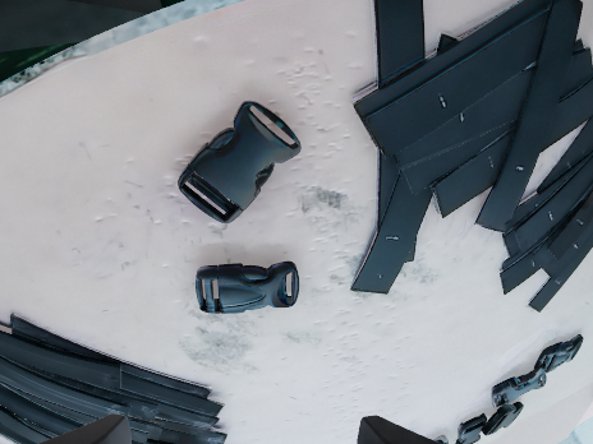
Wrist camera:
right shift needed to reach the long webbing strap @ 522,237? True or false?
true
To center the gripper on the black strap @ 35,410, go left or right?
left
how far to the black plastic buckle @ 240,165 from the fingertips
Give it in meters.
0.092 meters
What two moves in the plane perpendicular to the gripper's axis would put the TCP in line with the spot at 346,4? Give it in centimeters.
right: 3.8 centimeters and up: 12.3 centimeters
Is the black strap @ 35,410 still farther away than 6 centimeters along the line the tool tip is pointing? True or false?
true
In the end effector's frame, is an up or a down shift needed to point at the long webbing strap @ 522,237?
up
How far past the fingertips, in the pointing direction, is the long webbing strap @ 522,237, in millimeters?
88 millimeters
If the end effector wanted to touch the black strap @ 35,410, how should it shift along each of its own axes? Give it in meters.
left: 0.145 meters, down: 0.108 meters and forward: 0.111 meters
